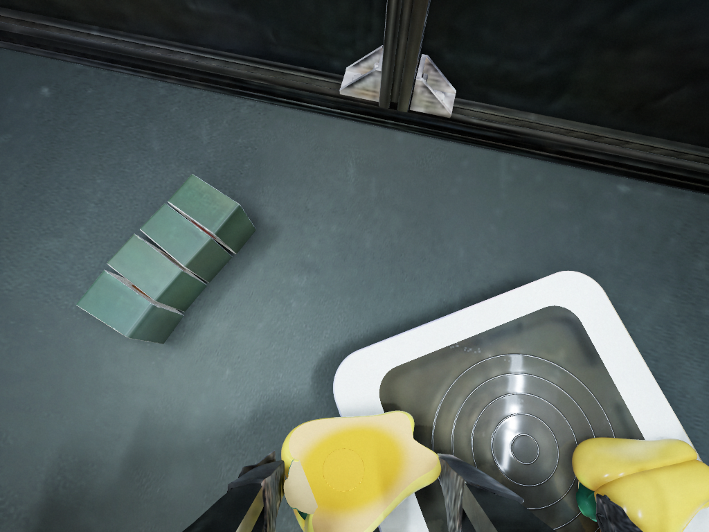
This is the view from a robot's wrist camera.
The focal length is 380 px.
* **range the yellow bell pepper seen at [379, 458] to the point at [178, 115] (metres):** 0.26
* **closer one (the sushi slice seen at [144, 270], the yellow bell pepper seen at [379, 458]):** yellow bell pepper
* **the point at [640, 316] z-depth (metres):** 0.23
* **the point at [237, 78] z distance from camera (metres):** 0.26
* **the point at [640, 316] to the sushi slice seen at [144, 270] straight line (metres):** 0.29
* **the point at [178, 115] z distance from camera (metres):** 0.27
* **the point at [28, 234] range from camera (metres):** 0.25
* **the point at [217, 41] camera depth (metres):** 0.27
